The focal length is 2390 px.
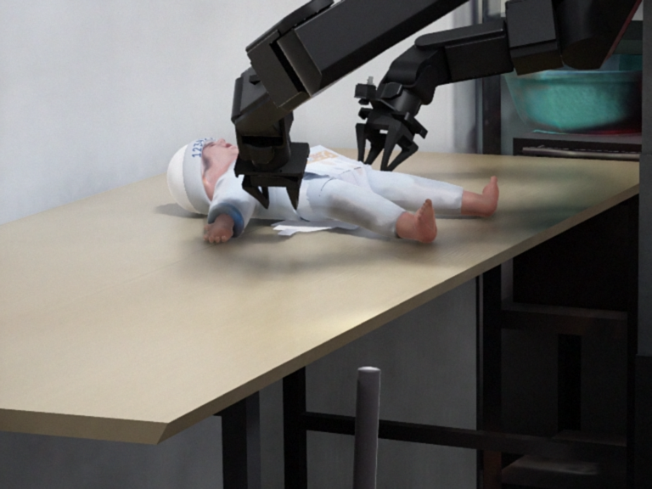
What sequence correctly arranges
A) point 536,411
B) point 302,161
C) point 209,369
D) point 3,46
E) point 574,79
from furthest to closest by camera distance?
1. point 536,411
2. point 574,79
3. point 3,46
4. point 302,161
5. point 209,369

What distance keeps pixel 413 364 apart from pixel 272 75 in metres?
1.413

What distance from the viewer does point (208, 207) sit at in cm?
371.1

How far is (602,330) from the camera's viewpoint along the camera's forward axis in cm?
431.4

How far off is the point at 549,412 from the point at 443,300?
1.846 feet

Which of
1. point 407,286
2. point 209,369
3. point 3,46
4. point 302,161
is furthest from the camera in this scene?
point 3,46

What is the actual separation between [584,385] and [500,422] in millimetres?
461

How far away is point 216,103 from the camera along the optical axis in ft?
14.442

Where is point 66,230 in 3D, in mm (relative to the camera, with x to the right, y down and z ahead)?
(-394, -21, 3629)

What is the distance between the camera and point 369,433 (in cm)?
282.2

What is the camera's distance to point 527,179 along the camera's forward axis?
406.6 cm

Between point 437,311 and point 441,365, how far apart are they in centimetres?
10.2

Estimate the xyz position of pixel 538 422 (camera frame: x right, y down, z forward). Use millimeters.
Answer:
(437, 366, 4906)

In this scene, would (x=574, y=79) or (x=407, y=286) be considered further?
(x=574, y=79)

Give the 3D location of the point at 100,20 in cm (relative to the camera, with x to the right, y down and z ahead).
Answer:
(-37.5, -37.2, 397.0)

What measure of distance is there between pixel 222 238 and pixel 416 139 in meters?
0.978

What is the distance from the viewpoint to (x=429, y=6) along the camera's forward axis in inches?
121.96

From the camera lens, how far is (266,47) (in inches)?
123.90

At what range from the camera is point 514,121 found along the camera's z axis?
4820mm

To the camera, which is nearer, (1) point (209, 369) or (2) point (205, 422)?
(1) point (209, 369)

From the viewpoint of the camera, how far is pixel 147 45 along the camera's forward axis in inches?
162.68

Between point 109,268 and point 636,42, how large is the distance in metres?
1.691

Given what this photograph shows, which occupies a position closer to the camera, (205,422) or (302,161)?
(302,161)
